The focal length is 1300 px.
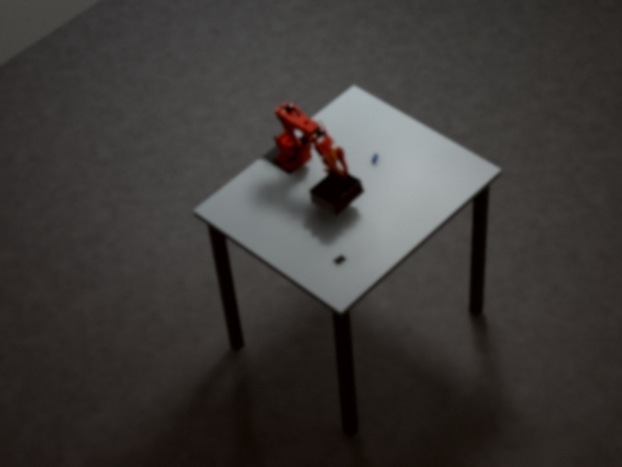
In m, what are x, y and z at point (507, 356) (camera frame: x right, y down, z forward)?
(0.706, 0.441, 4.663)

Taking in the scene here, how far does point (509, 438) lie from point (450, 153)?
995mm

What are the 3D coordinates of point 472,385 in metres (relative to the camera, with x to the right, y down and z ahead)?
(0.571, 0.537, 4.590)

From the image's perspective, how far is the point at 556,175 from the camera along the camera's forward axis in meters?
5.240

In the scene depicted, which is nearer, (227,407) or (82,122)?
(227,407)

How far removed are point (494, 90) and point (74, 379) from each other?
2190mm

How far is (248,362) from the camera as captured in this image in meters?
4.723

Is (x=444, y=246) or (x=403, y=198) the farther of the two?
(x=444, y=246)

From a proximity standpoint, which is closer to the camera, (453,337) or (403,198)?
(403,198)

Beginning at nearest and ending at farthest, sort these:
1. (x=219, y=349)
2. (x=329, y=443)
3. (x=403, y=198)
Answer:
(x=403, y=198) → (x=329, y=443) → (x=219, y=349)

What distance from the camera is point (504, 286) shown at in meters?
4.878

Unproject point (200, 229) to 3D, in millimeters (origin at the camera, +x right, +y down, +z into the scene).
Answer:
(-439, -17, 5176)

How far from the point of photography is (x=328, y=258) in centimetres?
405.0

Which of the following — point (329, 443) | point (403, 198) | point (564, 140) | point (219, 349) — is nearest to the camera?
point (403, 198)

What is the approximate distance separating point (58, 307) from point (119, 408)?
54.6 centimetres

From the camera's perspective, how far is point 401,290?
4899 mm

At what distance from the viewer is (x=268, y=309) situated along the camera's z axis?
487.9cm

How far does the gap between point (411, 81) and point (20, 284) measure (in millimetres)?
1895

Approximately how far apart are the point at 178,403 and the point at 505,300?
1.266 m

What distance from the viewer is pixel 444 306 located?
4833 millimetres

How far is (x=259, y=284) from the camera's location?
4.964m

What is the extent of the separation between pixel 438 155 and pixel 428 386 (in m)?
0.850

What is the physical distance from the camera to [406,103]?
558.2cm
